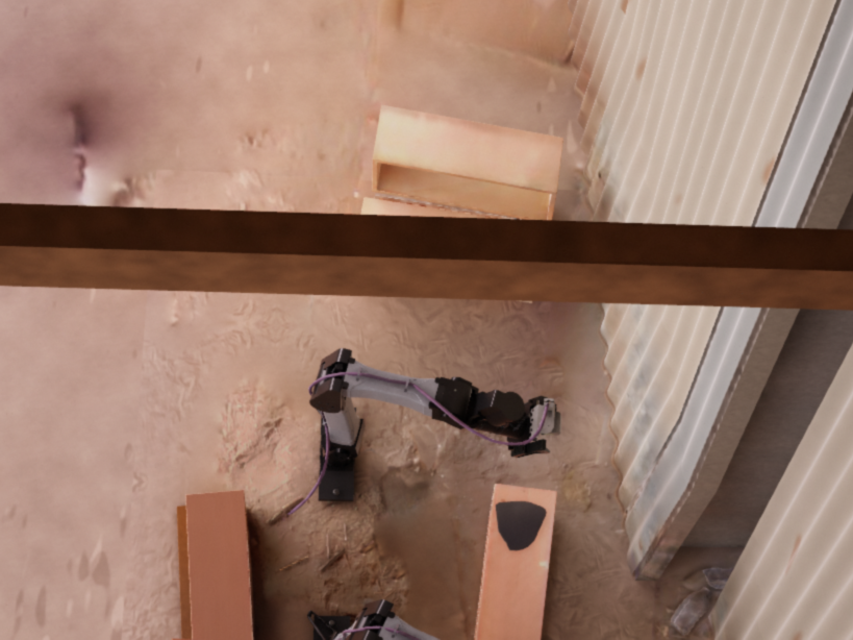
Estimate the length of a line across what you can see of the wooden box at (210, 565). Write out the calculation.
True size ≈ 11.8 cm
Edges: (188, 567), (248, 564)
Apparent size = √((248 - 188)² + (567 - 564)²) = 60 px
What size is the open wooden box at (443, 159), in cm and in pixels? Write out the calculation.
True size ≈ 39.5 cm
Edges: (374, 147), (558, 181)
Apparent size = √((558 - 374)² + (181 - 147)²) = 187 px
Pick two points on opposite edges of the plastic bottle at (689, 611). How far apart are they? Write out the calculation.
True size ≈ 10.7 cm
Edges: (676, 628), (708, 589)
Apparent size = √((708 - 676)² + (628 - 589)²) = 50 px
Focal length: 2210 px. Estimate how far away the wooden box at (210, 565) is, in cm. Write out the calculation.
Distance = focal length · true size / apparent size = 2210 · 11.8 / 60 = 434.6 cm
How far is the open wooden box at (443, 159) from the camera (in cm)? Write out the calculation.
Distance = focal length · true size / apparent size = 2210 · 39.5 / 187 = 466.8 cm
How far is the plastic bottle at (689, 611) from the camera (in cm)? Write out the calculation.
Distance = focal length · true size / apparent size = 2210 · 10.7 / 50 = 472.9 cm
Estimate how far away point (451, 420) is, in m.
4.255
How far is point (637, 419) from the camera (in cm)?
449.9
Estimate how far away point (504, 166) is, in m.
4.674
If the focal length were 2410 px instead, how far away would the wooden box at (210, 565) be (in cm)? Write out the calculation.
Distance = focal length · true size / apparent size = 2410 · 11.8 / 60 = 474.0 cm
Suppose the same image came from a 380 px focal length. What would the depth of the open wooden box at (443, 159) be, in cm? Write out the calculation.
Distance = focal length · true size / apparent size = 380 · 39.5 / 187 = 80.3 cm
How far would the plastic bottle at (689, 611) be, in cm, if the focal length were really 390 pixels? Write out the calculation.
Distance = focal length · true size / apparent size = 390 · 10.7 / 50 = 83.5 cm
